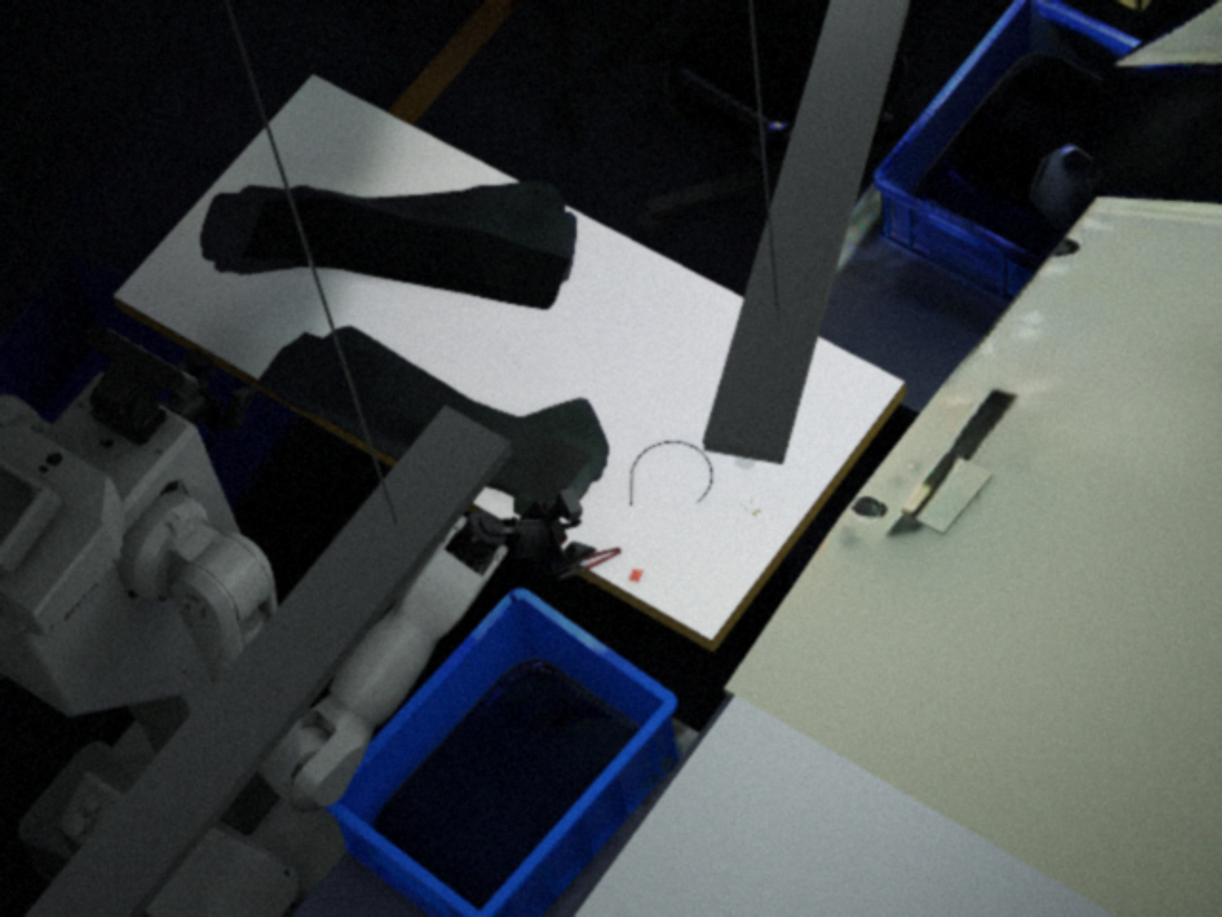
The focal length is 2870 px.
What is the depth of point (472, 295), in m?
4.825
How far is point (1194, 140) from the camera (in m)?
4.867
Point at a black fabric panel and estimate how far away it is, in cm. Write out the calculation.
Location: (531, 270)
Endpoints: (420, 284), (433, 223)
Size in the image = sqrt((433 - 420)^2 + (284 - 223)^2) = 62 px
True size: about 11.0 cm
Distance = focal length * true size / size in the image = 2870 * 11.0 / 62 = 509.2 cm
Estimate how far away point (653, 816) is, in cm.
433.5
